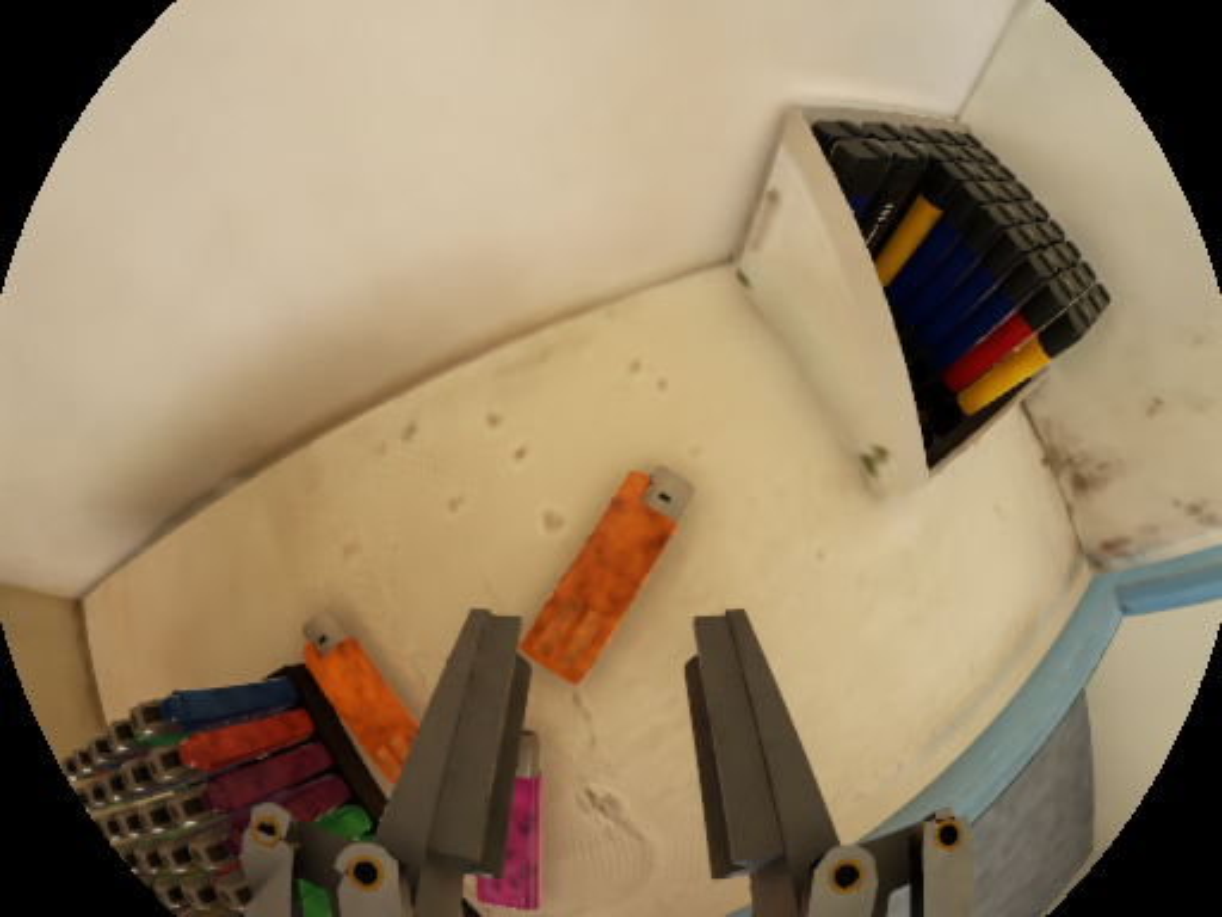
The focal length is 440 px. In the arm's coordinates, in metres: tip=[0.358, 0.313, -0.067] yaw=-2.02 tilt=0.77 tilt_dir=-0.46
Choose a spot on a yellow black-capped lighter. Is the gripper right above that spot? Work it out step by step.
Yellow black-capped lighter: pixel (1027, 354)
Spot straight below the gripper: (607, 634)
Offset right in the image ≈ 0.153 m
Offset up in the image ≈ 0.081 m
Image right, in the arm's axes = (cos(yaw), sin(yaw)) = (cos(-2.02), sin(-2.02)) = (-0.434, -0.901)
Image up, in the arm's axes = (-sin(yaw), cos(yaw)) = (0.901, -0.434)
Move = offset right × image right + offset up × image up = 0.153 × (-0.434, -0.901) + 0.081 × (0.901, -0.434) = (0.007, -0.173) m
Goal = tip + move = (0.358, 0.313) + (0.007, -0.173) = (0.365, 0.140) m
Length of the move = √(0.007² + (-0.173)²) = 0.173 m
Lined up (within 0.02 m)? 0.173 ≥ 0.02, so no
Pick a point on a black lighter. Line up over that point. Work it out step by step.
Black lighter: pixel (898, 180)
Spot straight below the gripper: (607, 634)
Offset right in the image ≈ 0.103 m
Offset up in the image ≈ 0.142 m
Image right, in the arm's axes = (cos(yaw), sin(yaw)) = (cos(-2.02), sin(-2.02)) = (-0.434, -0.901)
Image up, in the arm's axes = (-sin(yaw), cos(yaw)) = (0.901, -0.434)
Move = offset right × image right + offset up × image up = 0.103 × (-0.434, -0.901) + 0.142 × (0.901, -0.434) = (0.083, -0.154) m
Goal = tip + move = (0.358, 0.313) + (0.083, -0.154) = (0.441, 0.159) m
Length of the move = √(0.083² + (-0.154)²) = 0.175 m
Lined up already (within 0.02 m)? 0.175 ≥ 0.02, so no
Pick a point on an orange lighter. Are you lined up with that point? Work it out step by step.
Orange lighter: pixel (628, 524)
Spot straight below the gripper: (607, 634)
Offset right in the image ≈ 0.006 m
Offset up in the image ≈ 0.035 m
Image right, in the arm's axes = (cos(yaw), sin(yaw)) = (cos(-2.02), sin(-2.02)) = (-0.434, -0.901)
Image up, in the arm's axes = (-sin(yaw), cos(yaw)) = (0.901, -0.434)
Move = offset right × image right + offset up × image up = 0.006 × (-0.434, -0.901) + 0.035 × (0.901, -0.434) = (0.029, -0.021) m
Goal = tip + move = (0.358, 0.313) + (0.029, -0.021) = (0.387, 0.292) m
Length of the move = √(0.029² + (-0.021)²) = 0.036 m
Lined up (within 0.02 m)? 0.036 ≥ 0.02, so no
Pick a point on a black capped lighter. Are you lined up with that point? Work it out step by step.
Black capped lighter: pixel (994, 213)
Spot straight below the gripper: (607, 634)
Offset right in the image ≈ 0.136 m
Offset up in the image ≈ 0.125 m
Image right, in the arm's axes = (cos(yaw), sin(yaw)) = (cos(-2.02), sin(-2.02)) = (-0.434, -0.901)
Image up, in the arm's axes = (-sin(yaw), cos(yaw)) = (0.901, -0.434)
Move = offset right × image right + offset up × image up = 0.136 × (-0.434, -0.901) + 0.125 × (0.901, -0.434) = (0.054, -0.177) m
Goal = tip + move = (0.358, 0.313) + (0.054, -0.177) = (0.412, 0.136) m
Length of the move = √(0.054² + (-0.177)²) = 0.185 m
Lined up (within 0.02 m)? 0.185 ≥ 0.02, so no
